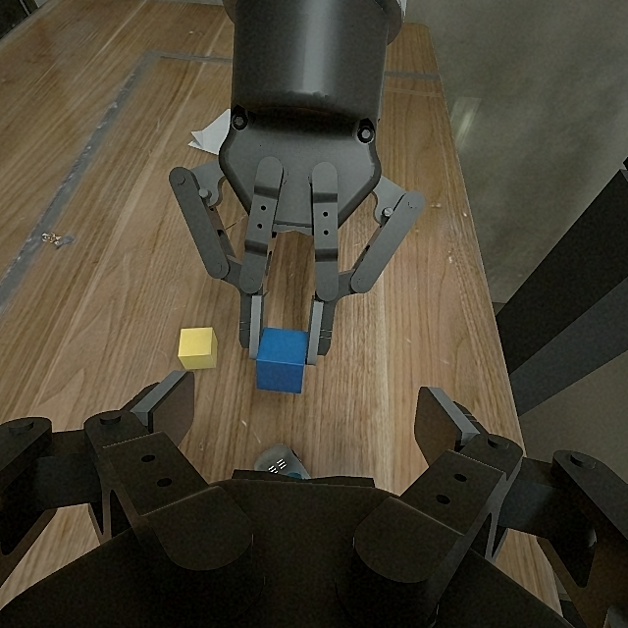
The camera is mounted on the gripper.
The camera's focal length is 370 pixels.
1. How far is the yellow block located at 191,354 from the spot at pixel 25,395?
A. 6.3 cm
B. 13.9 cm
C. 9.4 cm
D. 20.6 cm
B. 13.9 cm
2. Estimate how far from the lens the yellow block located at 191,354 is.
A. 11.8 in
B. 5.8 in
A. 11.8 in
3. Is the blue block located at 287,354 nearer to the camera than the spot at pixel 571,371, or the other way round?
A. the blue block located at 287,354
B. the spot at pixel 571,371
A. the blue block located at 287,354
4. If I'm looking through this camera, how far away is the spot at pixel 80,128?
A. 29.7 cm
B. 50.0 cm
B. 50.0 cm
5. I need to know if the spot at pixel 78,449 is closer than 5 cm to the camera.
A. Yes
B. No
B. No
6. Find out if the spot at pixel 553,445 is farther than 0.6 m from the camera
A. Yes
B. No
A. Yes
